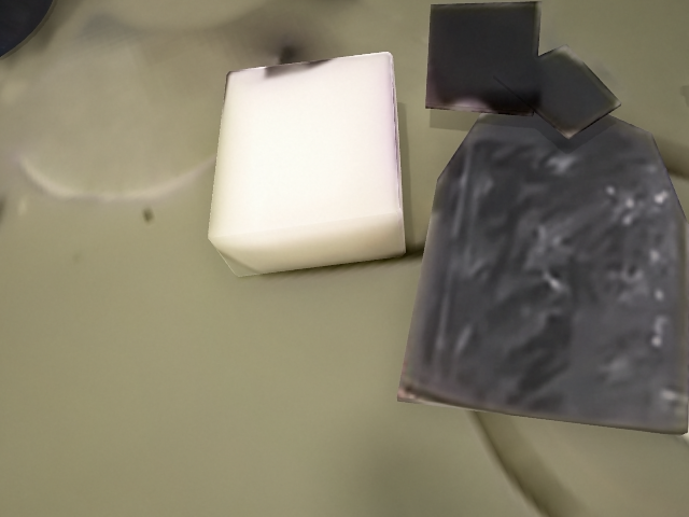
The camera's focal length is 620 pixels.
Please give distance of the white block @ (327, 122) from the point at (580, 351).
3.4 inches

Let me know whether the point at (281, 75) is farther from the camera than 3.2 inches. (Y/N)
Y

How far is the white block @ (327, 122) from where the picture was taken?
6.4 inches

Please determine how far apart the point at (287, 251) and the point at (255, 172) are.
0.9 inches

